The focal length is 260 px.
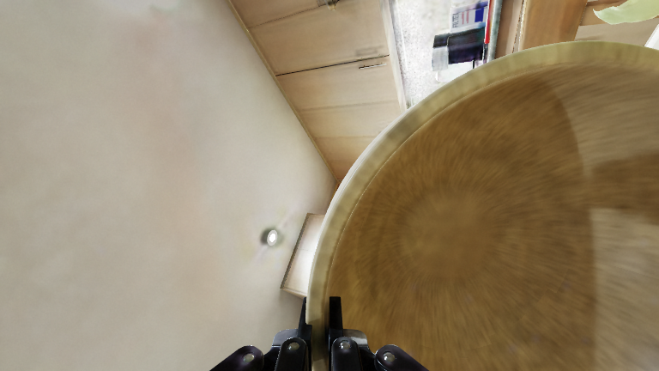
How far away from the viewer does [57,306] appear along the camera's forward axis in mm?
1128

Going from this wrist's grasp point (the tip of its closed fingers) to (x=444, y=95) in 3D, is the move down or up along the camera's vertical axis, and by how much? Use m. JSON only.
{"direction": "up", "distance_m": 0.120}

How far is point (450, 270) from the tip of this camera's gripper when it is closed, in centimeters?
16.4

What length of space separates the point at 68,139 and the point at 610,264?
1.679m

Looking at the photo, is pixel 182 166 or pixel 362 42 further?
pixel 362 42

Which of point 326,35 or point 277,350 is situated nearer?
point 277,350

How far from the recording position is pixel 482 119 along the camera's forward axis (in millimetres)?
193

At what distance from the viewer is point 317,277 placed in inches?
5.05

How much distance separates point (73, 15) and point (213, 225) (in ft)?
4.174

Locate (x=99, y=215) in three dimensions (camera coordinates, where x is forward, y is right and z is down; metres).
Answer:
(1.240, -1.112, 0.143)

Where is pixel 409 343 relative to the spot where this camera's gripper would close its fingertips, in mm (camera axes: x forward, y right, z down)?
(73, 77, 65)

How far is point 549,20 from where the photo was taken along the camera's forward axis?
0.341 meters

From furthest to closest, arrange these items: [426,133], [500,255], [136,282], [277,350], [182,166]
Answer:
[182,166], [136,282], [500,255], [426,133], [277,350]

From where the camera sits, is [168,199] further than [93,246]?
Yes

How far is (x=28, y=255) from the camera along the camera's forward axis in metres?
1.043

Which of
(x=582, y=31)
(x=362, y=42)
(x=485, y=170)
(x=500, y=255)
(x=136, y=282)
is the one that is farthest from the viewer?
(x=362, y=42)

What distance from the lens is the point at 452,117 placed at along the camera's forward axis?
18.1 cm

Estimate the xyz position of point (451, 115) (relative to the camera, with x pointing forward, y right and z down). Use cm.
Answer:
(17.8, 8.5, -4.8)

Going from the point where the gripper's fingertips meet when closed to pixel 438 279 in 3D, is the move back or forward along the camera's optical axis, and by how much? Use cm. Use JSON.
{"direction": "forward", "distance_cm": 10.3}

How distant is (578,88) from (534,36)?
11.43 inches

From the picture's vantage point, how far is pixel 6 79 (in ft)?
3.179

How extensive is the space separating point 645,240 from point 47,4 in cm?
181.6

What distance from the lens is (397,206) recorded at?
9.48 inches

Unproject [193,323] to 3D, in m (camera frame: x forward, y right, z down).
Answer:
(1.722, -0.911, 0.923)

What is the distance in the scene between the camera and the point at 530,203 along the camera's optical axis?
9.49 inches

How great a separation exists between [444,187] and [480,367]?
16.4 centimetres

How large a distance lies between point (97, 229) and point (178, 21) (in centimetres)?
124.6
